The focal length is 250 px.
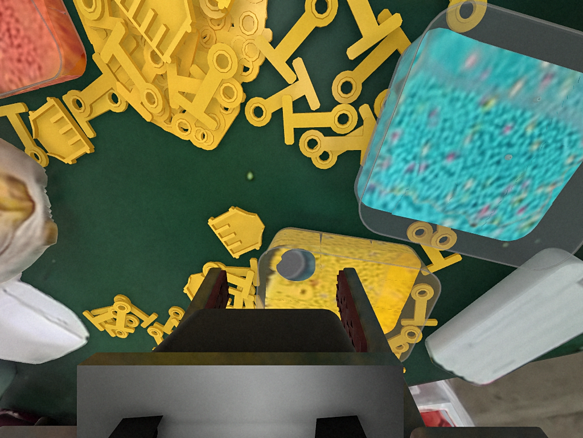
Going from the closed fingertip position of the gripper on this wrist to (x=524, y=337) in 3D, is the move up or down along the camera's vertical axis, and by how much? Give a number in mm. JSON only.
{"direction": "down", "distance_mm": 73}

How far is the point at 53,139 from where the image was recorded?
0.713ft

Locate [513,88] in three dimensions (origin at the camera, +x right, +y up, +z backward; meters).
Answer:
(0.133, 0.078, -0.146)

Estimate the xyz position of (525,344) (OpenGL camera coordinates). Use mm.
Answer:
(209, -112, -219)

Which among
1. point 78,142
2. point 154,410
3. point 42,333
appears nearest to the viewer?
point 154,410

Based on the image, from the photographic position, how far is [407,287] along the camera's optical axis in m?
0.223

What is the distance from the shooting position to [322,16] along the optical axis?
152mm

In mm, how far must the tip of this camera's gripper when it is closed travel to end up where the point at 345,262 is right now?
107

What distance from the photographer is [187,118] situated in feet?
0.623

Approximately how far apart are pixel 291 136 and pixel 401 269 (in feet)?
0.485

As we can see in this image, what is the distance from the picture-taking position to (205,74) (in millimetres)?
172

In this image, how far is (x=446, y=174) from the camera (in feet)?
0.550

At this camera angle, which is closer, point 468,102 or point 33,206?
point 468,102

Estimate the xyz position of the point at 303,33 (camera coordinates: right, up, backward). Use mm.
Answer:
(8, 118, -156)

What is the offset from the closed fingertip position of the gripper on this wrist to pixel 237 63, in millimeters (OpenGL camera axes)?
(-31, 134, -45)

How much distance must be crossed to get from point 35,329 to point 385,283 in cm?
48.5

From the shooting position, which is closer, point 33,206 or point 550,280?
point 550,280

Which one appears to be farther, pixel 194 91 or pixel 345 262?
pixel 345 262

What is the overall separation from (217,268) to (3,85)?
247mm

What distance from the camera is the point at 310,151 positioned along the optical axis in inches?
7.35

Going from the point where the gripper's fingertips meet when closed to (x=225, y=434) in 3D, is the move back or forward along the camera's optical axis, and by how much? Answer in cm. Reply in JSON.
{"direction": "back", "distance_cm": 9.7}

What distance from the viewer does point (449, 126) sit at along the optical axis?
6.16 inches

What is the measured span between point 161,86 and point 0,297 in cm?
38.8

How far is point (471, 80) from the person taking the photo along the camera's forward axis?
0.146m

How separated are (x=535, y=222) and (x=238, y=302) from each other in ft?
0.877

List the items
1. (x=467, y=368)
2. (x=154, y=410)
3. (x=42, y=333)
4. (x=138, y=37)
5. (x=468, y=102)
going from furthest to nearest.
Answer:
1. (x=42, y=333)
2. (x=467, y=368)
3. (x=138, y=37)
4. (x=468, y=102)
5. (x=154, y=410)

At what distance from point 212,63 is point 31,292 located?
38.3cm
